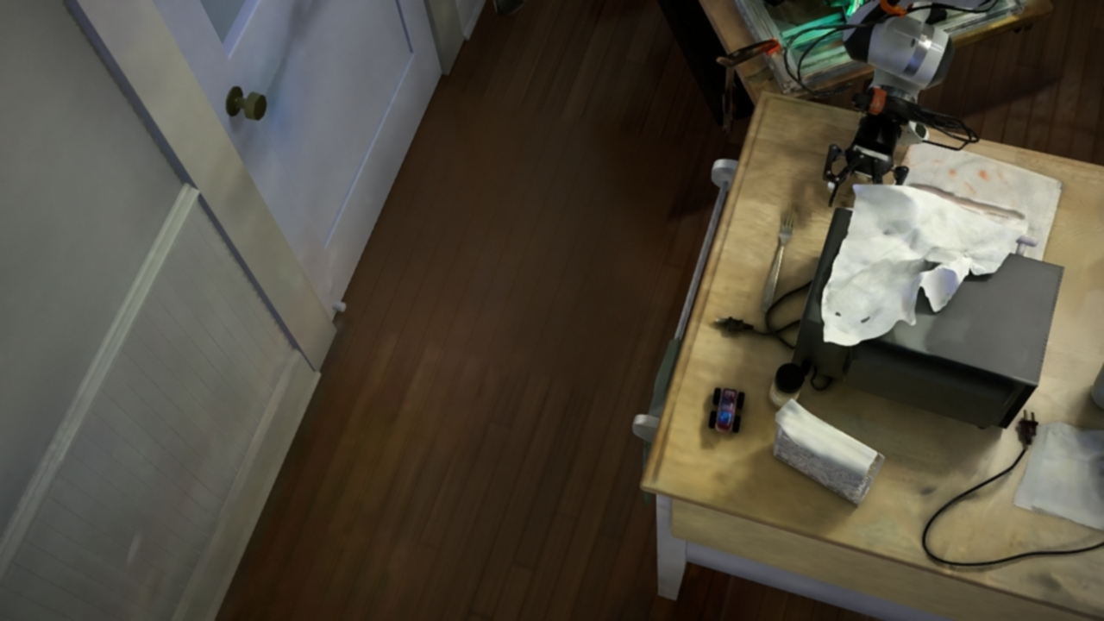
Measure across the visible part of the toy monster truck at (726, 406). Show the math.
Physical span ≈ 7.4 cm
Opposite edges: (723, 431), (730, 388)
Span in pixels = sqrt((730 - 723)^2 + (431 - 388)^2) = 44 px
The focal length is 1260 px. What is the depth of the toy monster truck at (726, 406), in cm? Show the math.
Distance = focal length * physical span / span in pixels = 1260 * 7.4 / 44 = 211.9 cm
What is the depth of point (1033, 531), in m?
1.979
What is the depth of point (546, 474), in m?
3.009
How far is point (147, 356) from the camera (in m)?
2.362
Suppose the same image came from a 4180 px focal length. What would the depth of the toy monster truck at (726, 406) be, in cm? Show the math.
Distance = focal length * physical span / span in pixels = 4180 * 7.4 / 44 = 703.0 cm
